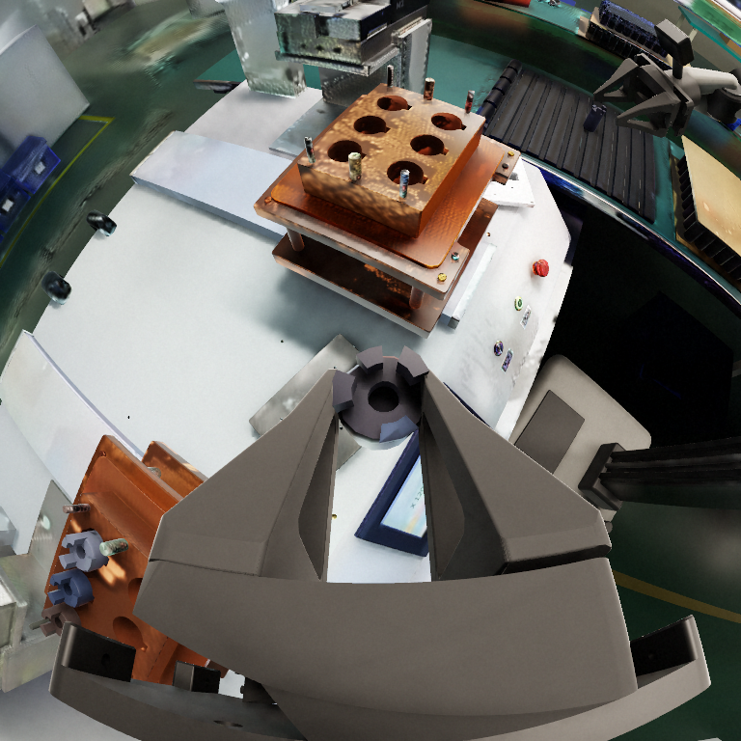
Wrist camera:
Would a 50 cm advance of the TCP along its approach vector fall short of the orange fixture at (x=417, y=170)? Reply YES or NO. NO
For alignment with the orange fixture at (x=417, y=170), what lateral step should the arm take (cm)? right 3.4 cm
